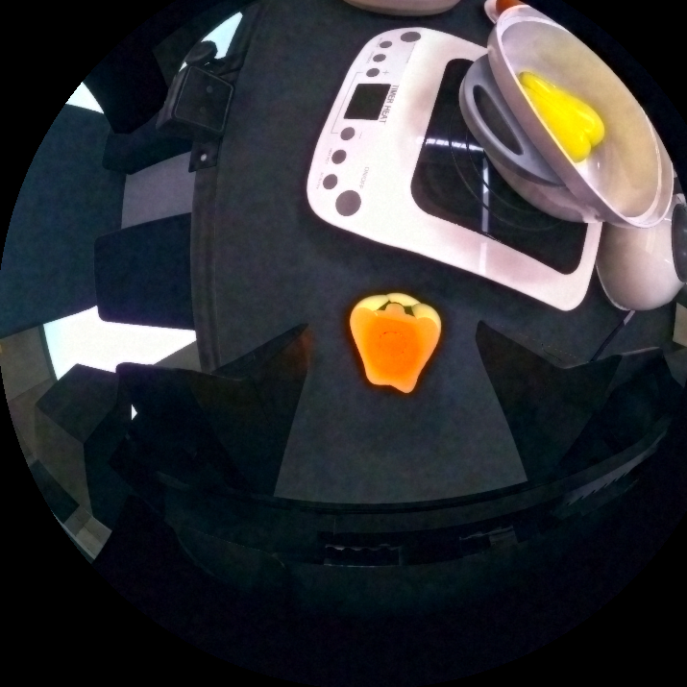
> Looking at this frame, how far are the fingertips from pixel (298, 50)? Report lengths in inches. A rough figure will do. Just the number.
9
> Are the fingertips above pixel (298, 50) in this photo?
no
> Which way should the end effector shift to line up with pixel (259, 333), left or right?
left
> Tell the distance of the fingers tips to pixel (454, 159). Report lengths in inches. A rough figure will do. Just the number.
4
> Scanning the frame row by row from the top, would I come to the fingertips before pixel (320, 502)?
yes
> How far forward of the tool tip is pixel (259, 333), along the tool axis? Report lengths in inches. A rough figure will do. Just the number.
2
